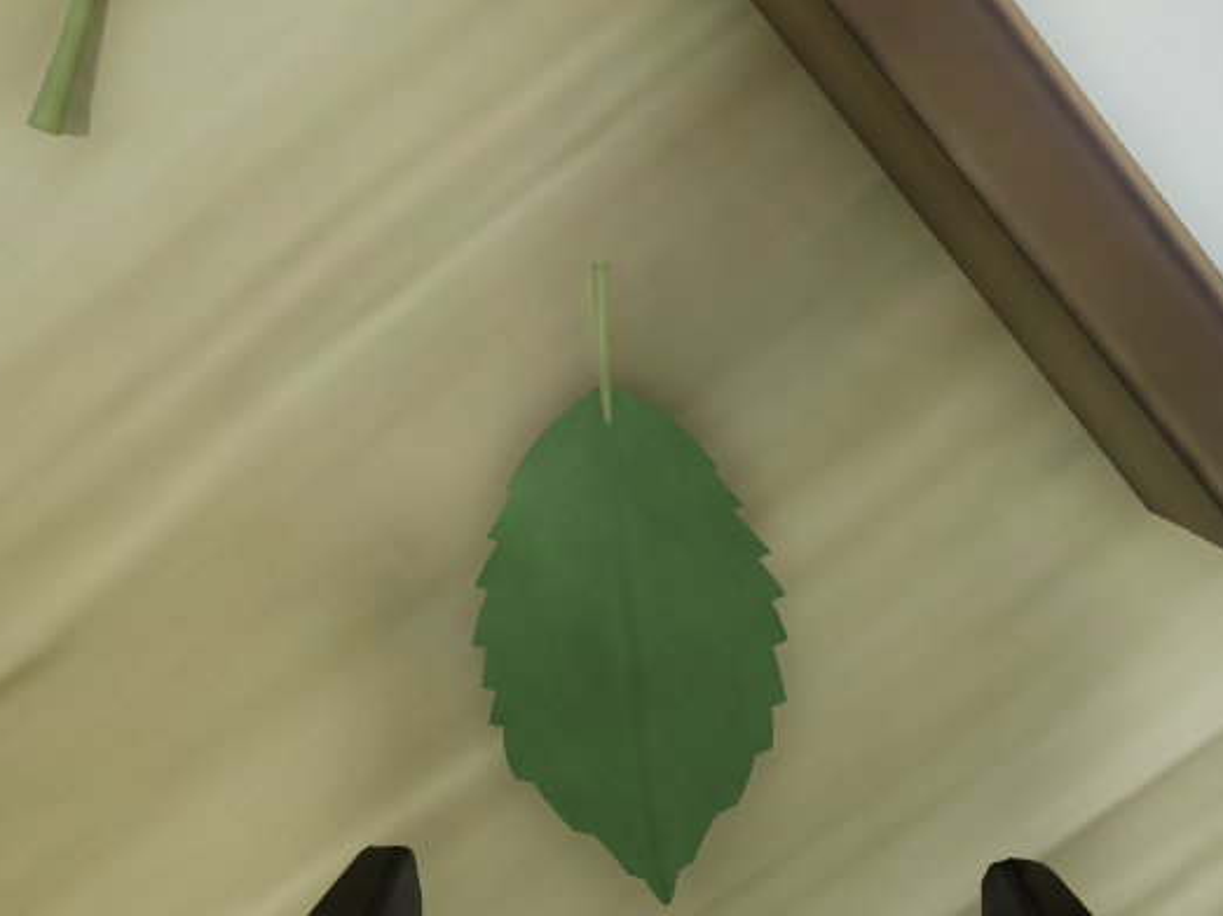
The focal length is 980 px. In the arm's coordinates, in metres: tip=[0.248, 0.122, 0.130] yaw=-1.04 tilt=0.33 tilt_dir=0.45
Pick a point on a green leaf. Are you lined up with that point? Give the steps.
Green leaf: at (596, 575)
Where the gripper would land: (676, 709)
Gap right in the image ≈ -0.011 m
Gap up in the image ≈ 0.018 m
Image right, in the arm's axes = (cos(yaw), sin(yaw)) = (cos(-1.04), sin(-1.04)) = (0.506, -0.862)
Image up, in the arm's axes = (-sin(yaw), cos(yaw)) = (0.862, 0.506)
Move = gap right × image right + gap up × image up = -0.011 × (0.506, -0.862) + 0.018 × (0.862, 0.506) = (0.010, 0.019) m
New position = tip + move = (0.248, 0.122) + (0.010, 0.019) = (0.258, 0.141) m
Distance to move = √(0.010² + 0.019²) = 0.021 m
Lined up (within 0.02 m)? 0.021 ≥ 0.02, so no
